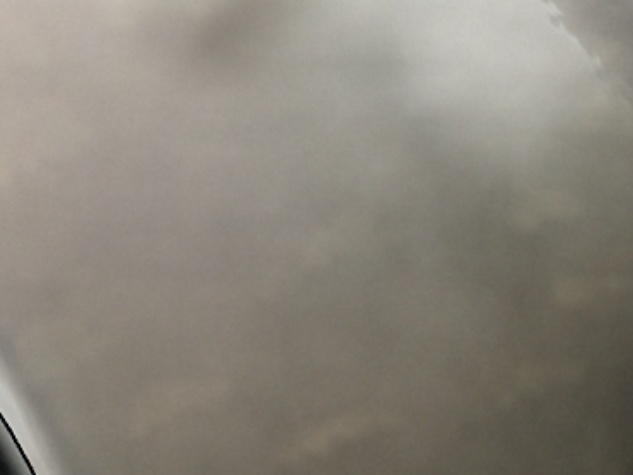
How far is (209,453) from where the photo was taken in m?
0.074

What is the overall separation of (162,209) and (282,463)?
1.6cm

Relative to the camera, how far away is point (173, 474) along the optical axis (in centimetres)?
7.4

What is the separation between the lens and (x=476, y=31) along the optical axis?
0.081m

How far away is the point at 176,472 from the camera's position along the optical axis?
7.4cm

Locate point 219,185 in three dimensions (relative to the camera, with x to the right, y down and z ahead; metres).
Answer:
(-0.006, -0.003, 0.074)

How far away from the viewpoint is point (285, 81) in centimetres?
7.6

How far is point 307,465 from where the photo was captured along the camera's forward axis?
2.92 inches

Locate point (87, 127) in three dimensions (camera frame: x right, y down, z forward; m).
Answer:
(-0.013, -0.006, 0.076)

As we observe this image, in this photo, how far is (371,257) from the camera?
0.074 metres

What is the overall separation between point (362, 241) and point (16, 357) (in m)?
0.021

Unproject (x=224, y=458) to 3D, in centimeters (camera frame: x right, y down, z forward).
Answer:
(-0.5, 1.2, 7.4)

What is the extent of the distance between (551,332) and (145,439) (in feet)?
0.080

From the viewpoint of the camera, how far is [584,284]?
0.258 feet

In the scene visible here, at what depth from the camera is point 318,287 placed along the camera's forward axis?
0.074 m

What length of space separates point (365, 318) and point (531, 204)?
0.012 metres

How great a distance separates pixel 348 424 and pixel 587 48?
2.9 centimetres
